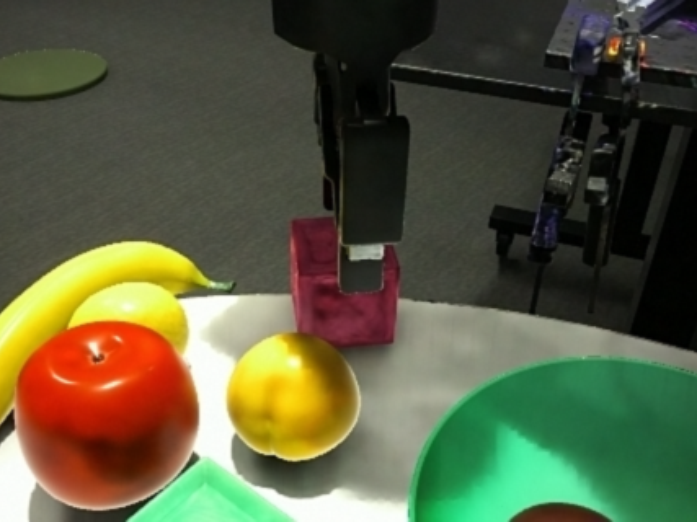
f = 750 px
I'd like the distance from the camera to the red fruit near (93, 408).
Answer: 0.284 meters
Report the point-to-point distance between point (20, 441) and the yellow fruit near (275, 380).
Answer: 0.105 meters
what's the real distance point (146, 312) to the red fruit near (93, 408)
Answer: 0.083 meters
How much distance separates the camera from the yellow fruit near (275, 380)?
Answer: 0.326 meters
Tell me the distance from the viewpoint to point (20, 441).
Answer: 0.300 meters
Does the camera see point (317, 160) at a greater distance than point (146, 312)?
Answer: Yes
Taking depth into account, what's the distance between point (346, 160) and point (500, 22)?
Answer: 0.490 meters
